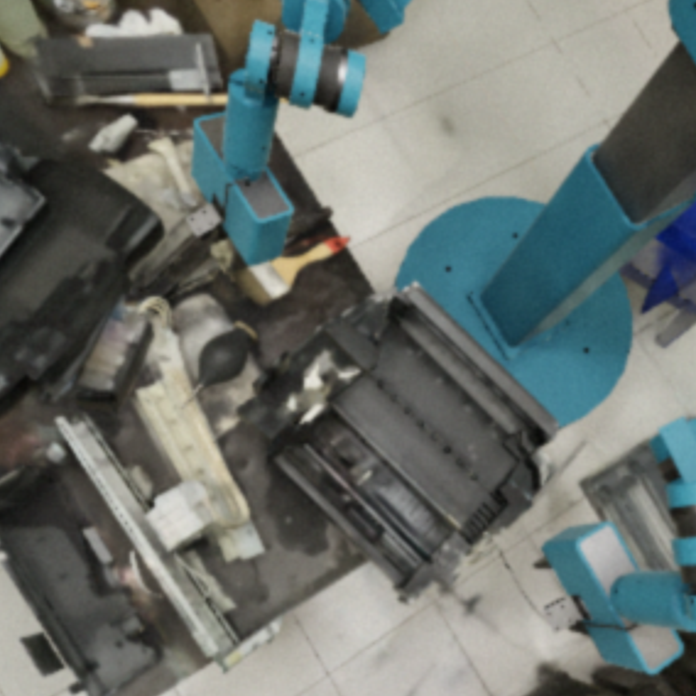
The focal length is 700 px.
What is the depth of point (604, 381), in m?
1.574
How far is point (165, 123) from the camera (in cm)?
102.1
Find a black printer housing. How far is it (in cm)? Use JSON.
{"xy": [91, 241], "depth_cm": 89.4}
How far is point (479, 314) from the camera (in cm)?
153.8
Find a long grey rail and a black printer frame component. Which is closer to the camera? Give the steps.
Long grey rail: pixel (158, 528), depth ~ 83.6 cm
Black printer frame component: pixel (425, 408), depth ~ 99.2 cm
Depths: 83.6 < 99.2
Closer: long grey rail
